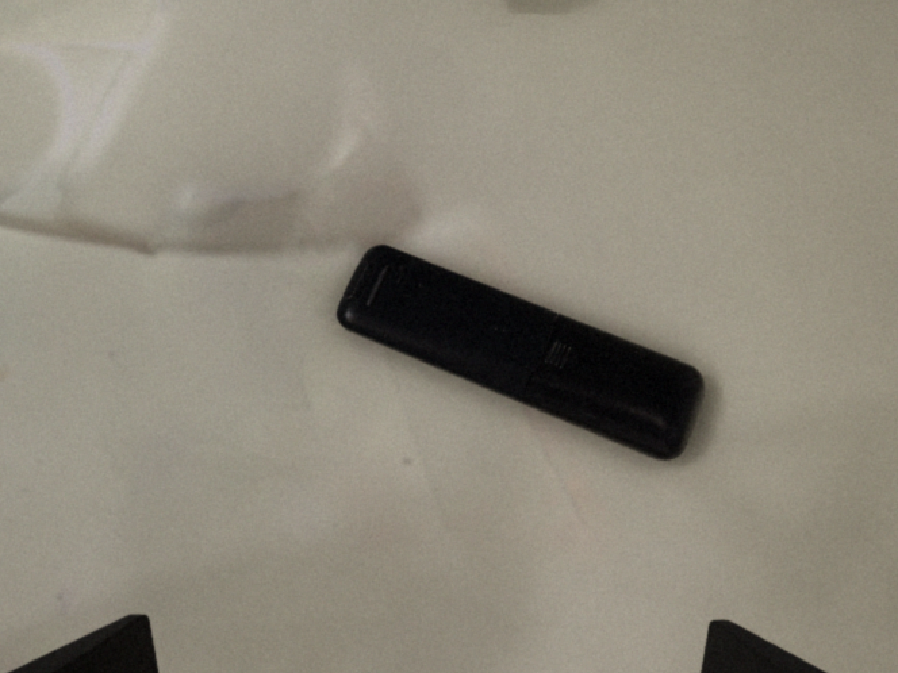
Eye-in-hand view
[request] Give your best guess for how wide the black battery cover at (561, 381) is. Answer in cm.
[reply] ~3.6 centimeters.
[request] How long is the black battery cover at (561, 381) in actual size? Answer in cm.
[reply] ~6.1 centimeters.
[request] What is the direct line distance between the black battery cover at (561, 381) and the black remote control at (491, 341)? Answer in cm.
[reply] ~3.0 centimeters.
